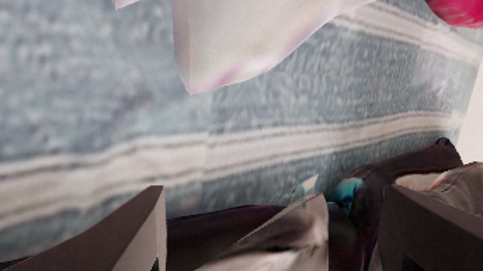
Where is the spot at <32, 2> left-right relative to the gripper fingers, and how far in centimeters? -> left: 6.0 cm
Where along the depth axis is the spot at <32, 2>, counting from the camera in centimeters? -> 15.7 cm
